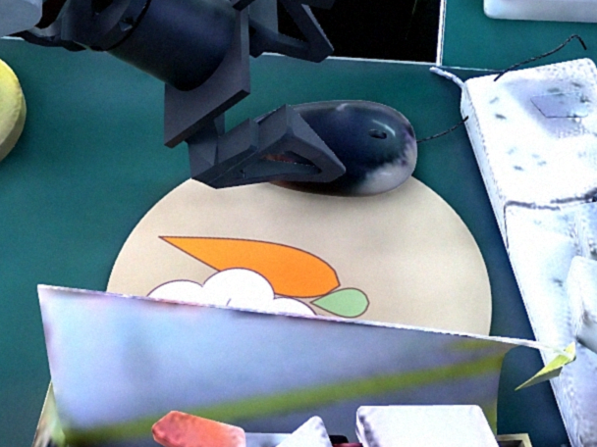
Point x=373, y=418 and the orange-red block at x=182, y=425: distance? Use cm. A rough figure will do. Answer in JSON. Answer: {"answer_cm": 9}
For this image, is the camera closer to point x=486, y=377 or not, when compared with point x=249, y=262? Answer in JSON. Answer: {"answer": true}
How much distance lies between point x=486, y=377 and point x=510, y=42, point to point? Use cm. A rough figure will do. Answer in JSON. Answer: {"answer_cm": 30}
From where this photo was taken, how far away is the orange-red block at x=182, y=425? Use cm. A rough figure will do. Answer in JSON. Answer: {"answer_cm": 59}
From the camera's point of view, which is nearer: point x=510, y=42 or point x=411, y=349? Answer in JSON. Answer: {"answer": "point x=411, y=349"}
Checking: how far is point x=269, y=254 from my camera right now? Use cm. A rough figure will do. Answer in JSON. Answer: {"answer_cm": 78}
